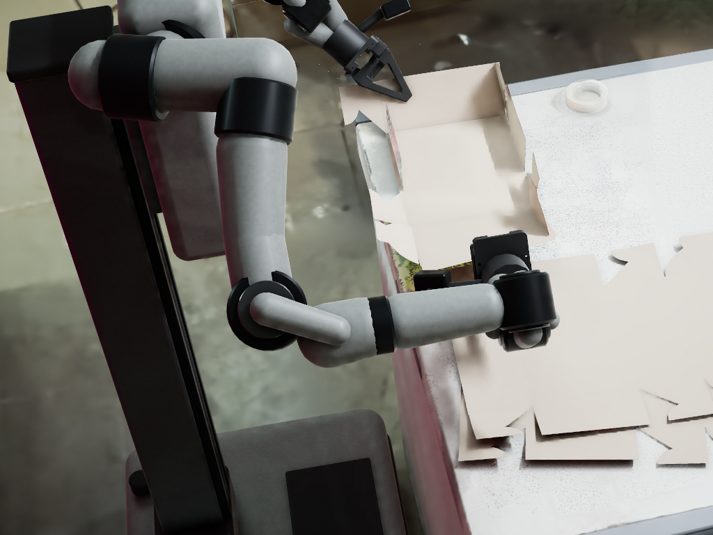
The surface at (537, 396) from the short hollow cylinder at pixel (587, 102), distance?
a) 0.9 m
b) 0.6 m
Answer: b
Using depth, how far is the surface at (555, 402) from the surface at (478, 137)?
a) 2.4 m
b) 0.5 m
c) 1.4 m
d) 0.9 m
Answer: b
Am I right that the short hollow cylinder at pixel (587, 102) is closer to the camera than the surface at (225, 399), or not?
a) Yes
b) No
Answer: a
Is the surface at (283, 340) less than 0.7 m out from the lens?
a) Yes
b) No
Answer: b
